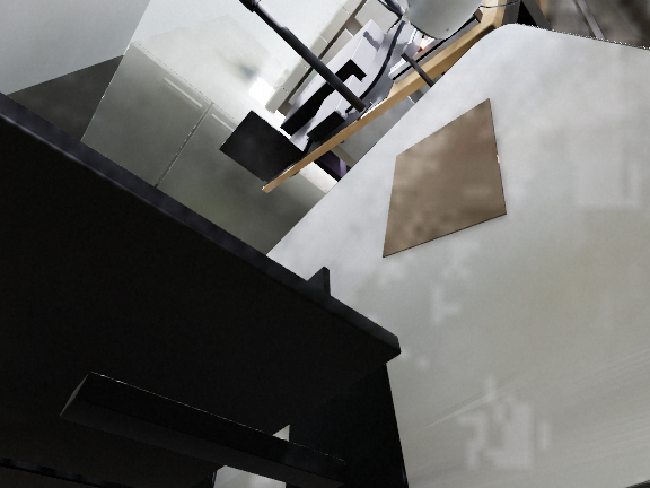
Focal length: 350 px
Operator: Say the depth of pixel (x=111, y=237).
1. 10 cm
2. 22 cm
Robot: 2
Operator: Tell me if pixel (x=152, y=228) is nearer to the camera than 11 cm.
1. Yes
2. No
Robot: 2
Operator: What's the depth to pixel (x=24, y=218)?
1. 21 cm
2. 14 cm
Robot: 1
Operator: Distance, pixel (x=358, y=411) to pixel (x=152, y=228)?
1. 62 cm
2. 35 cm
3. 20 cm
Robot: 2
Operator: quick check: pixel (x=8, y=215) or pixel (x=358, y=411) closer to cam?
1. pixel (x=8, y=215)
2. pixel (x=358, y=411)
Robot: 1
